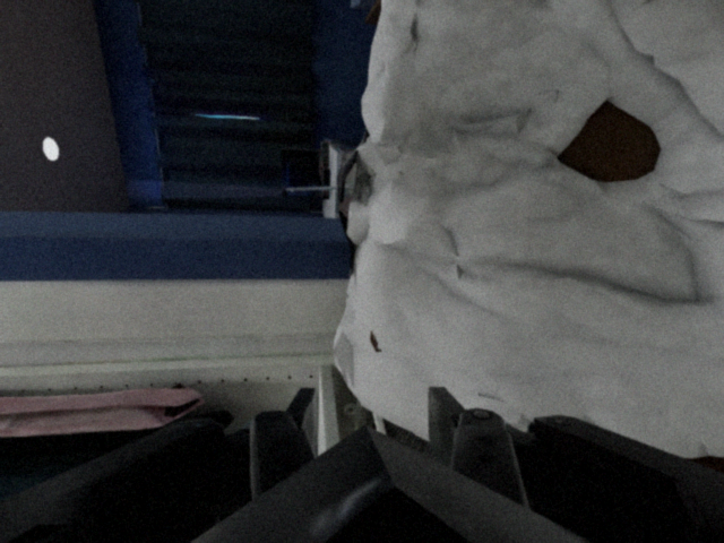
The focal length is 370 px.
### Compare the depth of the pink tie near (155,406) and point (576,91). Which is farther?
the pink tie near (155,406)

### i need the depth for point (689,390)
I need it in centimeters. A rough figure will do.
28 cm

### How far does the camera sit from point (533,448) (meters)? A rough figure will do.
0.09 m

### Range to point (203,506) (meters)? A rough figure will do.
0.09 m

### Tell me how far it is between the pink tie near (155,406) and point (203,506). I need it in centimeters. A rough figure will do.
44 cm

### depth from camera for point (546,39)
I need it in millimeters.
301 mm

